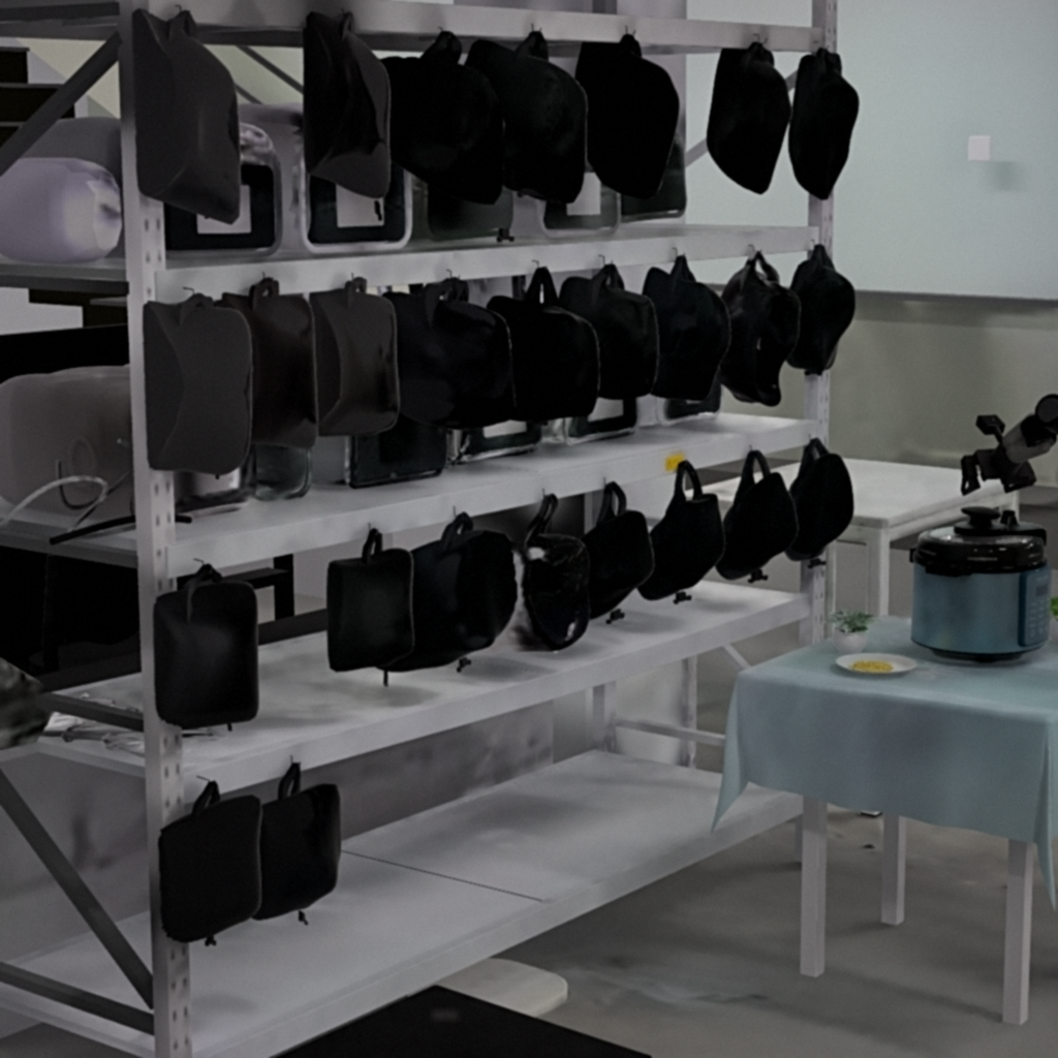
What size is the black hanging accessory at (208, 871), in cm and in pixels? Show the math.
Actual size: about 27.3 cm
Edge pixels: (208, 944), (210, 781)
Size in pixels = sqrt((210 - 208)^2 + (944 - 781)^2) = 163 px
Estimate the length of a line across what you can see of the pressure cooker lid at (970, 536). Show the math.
Actual size: about 24.4 cm
Edge pixels: (919, 536), (1046, 536)
Size in pixels = 1046 - 919 = 127 px
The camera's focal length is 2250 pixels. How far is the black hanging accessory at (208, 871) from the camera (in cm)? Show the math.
Depth = focal length * actual size / size in pixels = 2250 * 27.3 / 163 = 376.8 cm
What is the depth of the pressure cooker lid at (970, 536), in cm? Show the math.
Depth = focal length * actual size / size in pixels = 2250 * 24.4 / 127 = 432.3 cm
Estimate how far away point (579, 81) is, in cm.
424.6
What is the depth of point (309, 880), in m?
3.676
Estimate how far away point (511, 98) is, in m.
3.976
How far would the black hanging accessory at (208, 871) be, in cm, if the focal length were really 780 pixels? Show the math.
Depth = focal length * actual size / size in pixels = 780 * 27.3 / 163 = 130.6 cm
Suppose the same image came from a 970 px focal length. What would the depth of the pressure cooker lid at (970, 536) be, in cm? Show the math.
Depth = focal length * actual size / size in pixels = 970 * 24.4 / 127 = 186.4 cm
